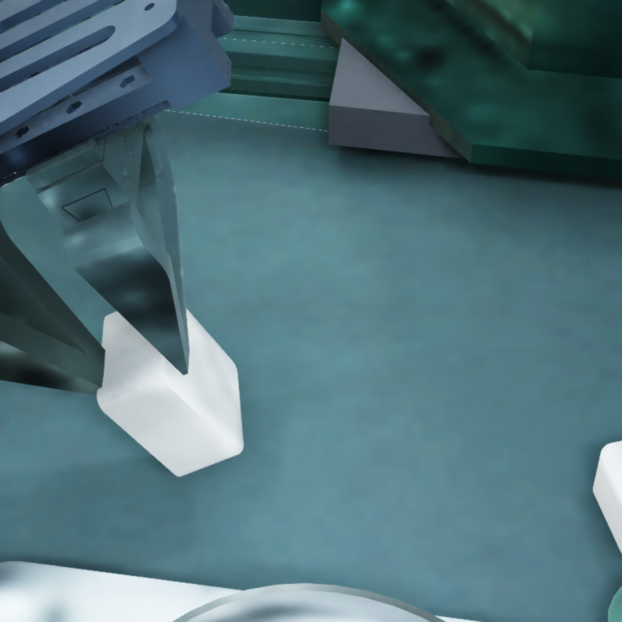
Find the depth of the point at x=481, y=126.
Options: 863 millimetres | 415 millimetres | 598 millimetres | 1245 millimetres
598 millimetres
Which is closer: the point at x=521, y=67, the point at x=83, y=259?
Options: the point at x=83, y=259 | the point at x=521, y=67
the point at x=83, y=259
I need the depth offset of the point at x=507, y=155 relative to the point at x=148, y=353, please.
Options: 416 millimetres | 209 millimetres | 105 millimetres
105 millimetres
So how far away from us is the point at x=0, y=580 in this picture?
Options: 477 millimetres | 325 millimetres
477 millimetres
What's the distance to the point at x=386, y=34 from the camera position?
Options: 1077 millimetres | 627 millimetres
627 millimetres
Estimate the real-world distance between the point at x=148, y=353 and the point at x=386, y=34.
Options: 190 millimetres | 124 millimetres | 53 millimetres | 81 millimetres
190 millimetres
